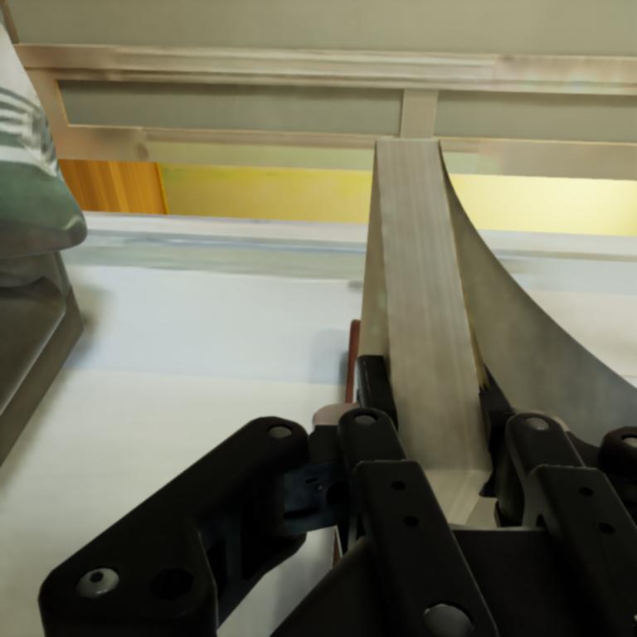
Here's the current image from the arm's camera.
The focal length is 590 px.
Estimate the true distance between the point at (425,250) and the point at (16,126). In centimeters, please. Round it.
Approximately 46 centimeters.

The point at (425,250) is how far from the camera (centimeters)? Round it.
It's roughly 17 centimeters from the lens.

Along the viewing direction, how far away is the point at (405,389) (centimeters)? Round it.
It's 14 centimeters away.

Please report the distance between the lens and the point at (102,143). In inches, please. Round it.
I'd say 66 inches.

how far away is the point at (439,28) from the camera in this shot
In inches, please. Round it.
Approximately 56 inches.

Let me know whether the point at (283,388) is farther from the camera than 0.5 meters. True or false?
true

